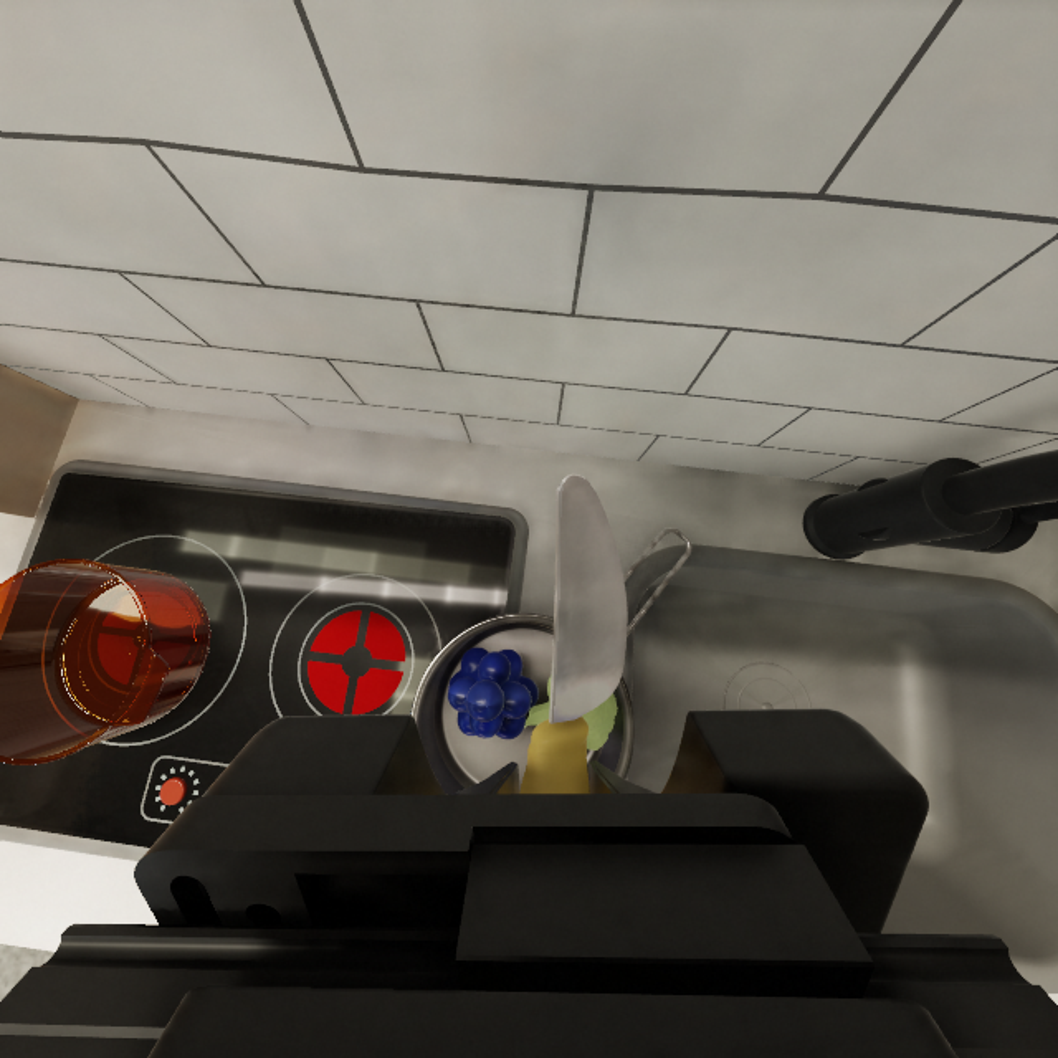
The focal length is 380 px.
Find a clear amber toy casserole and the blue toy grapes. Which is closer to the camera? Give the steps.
Clear amber toy casserole: at (123, 643), depth: about 20.1 cm
Blue toy grapes: at (496, 676), depth: about 17.5 cm
Compare the depths: 17.5 < 20.1
Answer: blue toy grapes
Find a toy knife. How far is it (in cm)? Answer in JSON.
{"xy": [599, 625], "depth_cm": 11.5}
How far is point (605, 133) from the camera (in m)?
0.07
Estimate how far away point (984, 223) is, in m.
0.08
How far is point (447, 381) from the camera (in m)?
0.17
